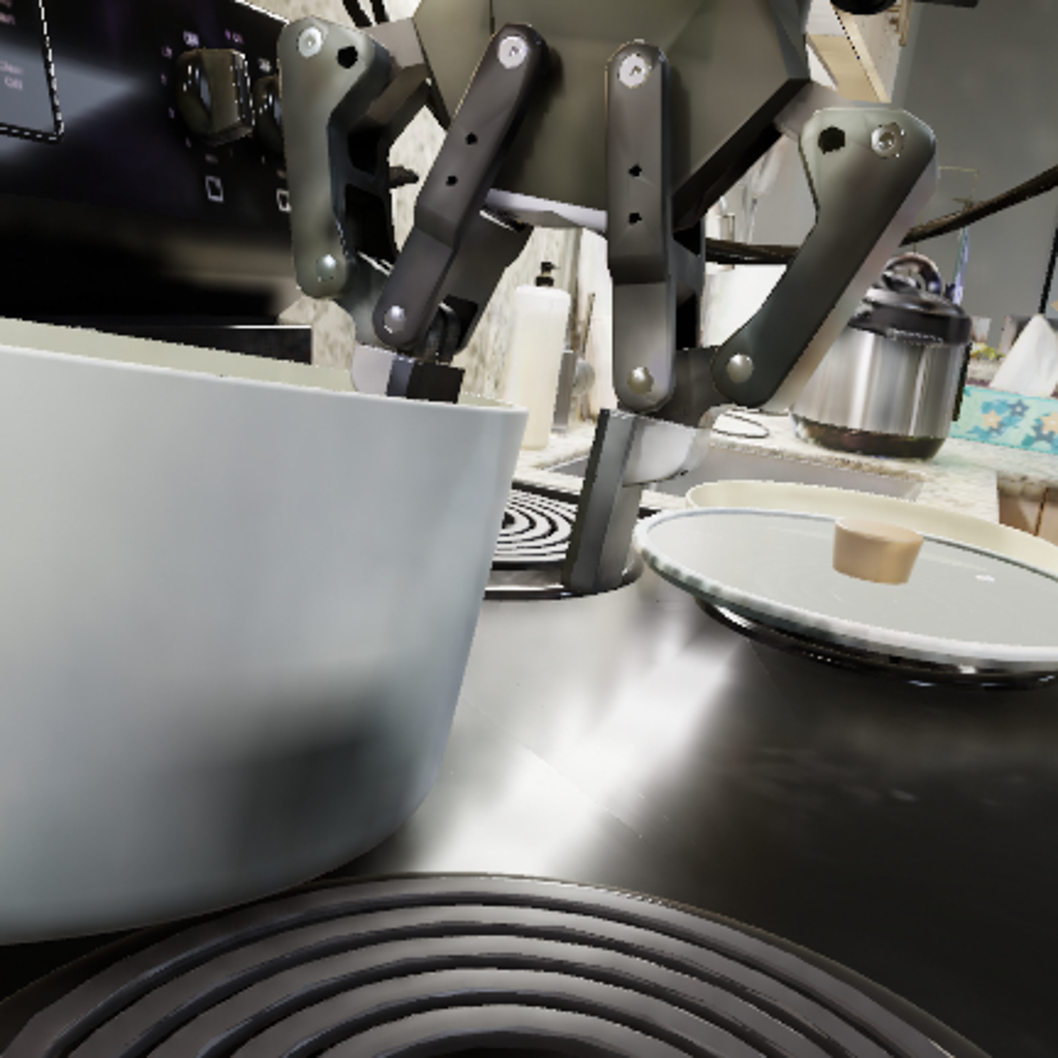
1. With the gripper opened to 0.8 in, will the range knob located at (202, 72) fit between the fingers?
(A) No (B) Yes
(A) No
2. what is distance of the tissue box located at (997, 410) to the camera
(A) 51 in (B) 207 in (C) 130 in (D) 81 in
(D) 81 in
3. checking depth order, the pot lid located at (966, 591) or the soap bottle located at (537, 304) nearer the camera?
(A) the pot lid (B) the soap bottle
(A) the pot lid
